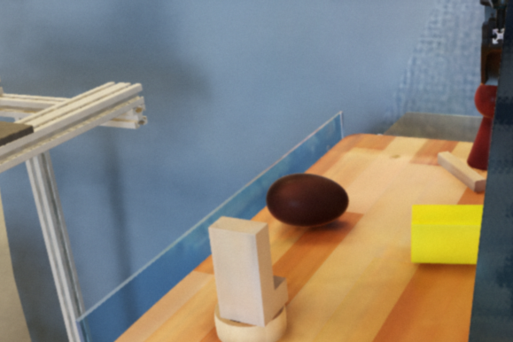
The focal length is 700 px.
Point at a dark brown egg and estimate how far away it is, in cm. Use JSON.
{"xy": [313, 204], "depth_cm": 49.3}
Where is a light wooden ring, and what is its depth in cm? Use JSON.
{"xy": [234, 330], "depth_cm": 38.3}
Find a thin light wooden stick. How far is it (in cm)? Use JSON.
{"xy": [471, 178], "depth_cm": 54.7}
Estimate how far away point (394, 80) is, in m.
0.728
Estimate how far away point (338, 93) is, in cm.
76.1
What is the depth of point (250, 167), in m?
0.842
